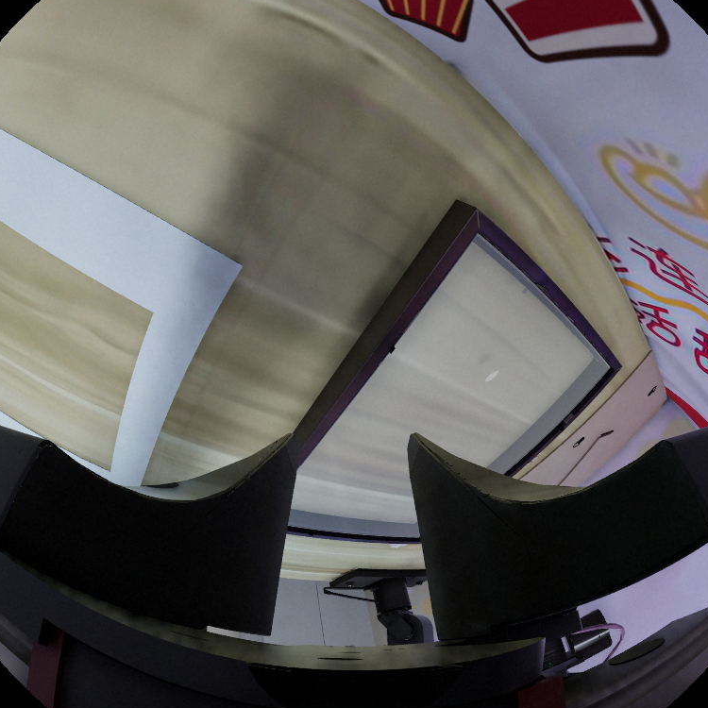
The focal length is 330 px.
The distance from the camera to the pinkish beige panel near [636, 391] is 30.4 cm.
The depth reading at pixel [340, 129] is 12.6 cm.
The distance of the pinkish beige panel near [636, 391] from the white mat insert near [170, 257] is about 49.3 cm.
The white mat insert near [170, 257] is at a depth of 14.5 cm.
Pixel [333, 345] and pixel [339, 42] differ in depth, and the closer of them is pixel [339, 42].
